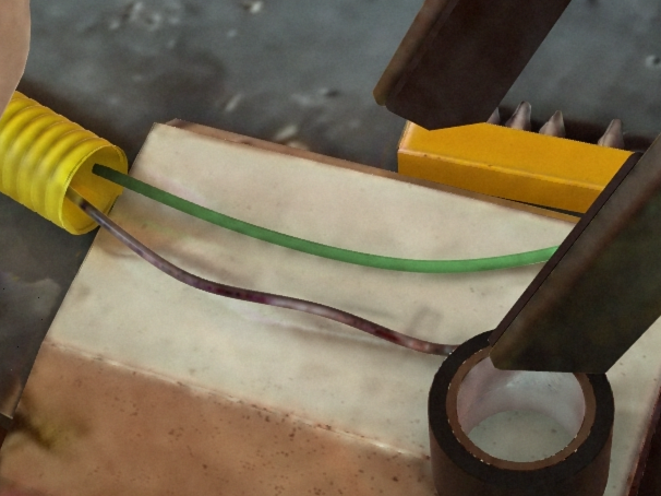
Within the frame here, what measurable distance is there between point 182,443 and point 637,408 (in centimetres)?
10.6

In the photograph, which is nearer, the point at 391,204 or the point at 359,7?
the point at 391,204

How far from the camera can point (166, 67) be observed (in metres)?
0.525

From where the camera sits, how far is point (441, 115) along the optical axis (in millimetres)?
385

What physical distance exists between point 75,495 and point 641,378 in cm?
13.4

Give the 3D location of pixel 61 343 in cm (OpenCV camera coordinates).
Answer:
(-6.5, 2.3, 46.4)

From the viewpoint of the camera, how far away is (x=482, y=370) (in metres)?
0.426

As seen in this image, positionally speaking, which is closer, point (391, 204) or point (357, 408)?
point (357, 408)

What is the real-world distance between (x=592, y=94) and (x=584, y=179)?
4.0 cm

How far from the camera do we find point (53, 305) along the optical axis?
0.480 metres

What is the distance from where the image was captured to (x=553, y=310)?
0.331 meters

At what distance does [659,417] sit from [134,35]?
18.4 centimetres

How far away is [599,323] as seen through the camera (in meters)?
0.339

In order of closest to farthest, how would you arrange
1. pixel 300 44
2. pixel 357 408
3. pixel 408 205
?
pixel 357 408
pixel 408 205
pixel 300 44

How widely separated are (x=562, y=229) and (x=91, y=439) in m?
0.126

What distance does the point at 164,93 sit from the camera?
1.705ft

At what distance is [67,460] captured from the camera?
450mm

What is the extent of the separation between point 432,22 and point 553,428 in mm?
118

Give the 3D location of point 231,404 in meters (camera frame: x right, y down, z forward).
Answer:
(-0.023, 0.037, 0.452)

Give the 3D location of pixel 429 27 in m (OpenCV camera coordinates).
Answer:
(0.019, -0.042, 0.367)

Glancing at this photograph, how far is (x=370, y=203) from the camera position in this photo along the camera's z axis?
485 millimetres

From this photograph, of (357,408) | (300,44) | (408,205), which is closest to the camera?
(357,408)

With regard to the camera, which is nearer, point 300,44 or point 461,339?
point 461,339
